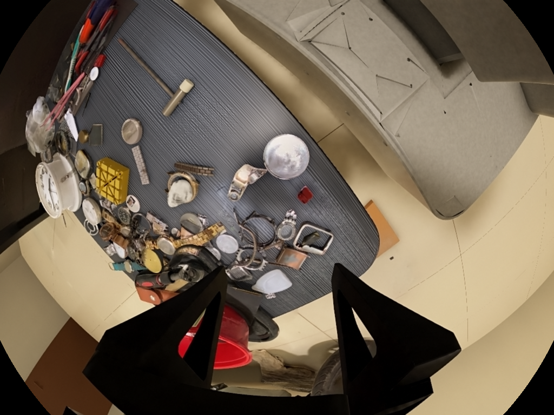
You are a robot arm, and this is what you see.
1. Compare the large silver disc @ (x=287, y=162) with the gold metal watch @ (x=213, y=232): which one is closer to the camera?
the large silver disc
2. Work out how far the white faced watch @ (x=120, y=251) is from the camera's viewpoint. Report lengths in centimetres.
27.1 centimetres
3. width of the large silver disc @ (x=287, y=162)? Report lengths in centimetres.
4.5 centimetres
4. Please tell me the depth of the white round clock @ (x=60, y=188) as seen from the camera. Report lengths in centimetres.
21.1 centimetres
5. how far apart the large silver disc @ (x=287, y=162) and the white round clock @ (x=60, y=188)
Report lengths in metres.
0.356 metres
